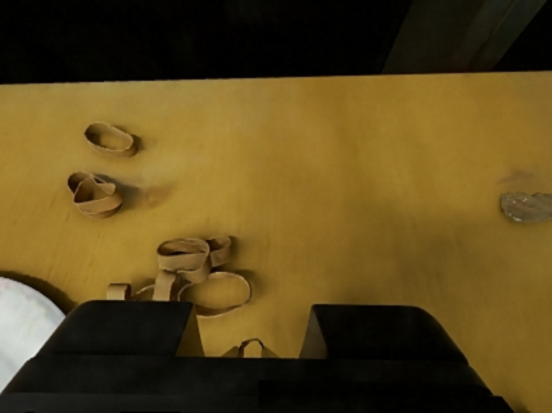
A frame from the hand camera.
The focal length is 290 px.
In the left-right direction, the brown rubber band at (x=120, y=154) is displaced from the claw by 0.119 m to the left.
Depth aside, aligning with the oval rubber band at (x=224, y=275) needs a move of 0.019 m to the left and 0.001 m up.
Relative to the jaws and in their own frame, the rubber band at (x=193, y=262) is 0.040 m to the left, 0.009 m up and 0.067 m forward.
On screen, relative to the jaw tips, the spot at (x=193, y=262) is higher.
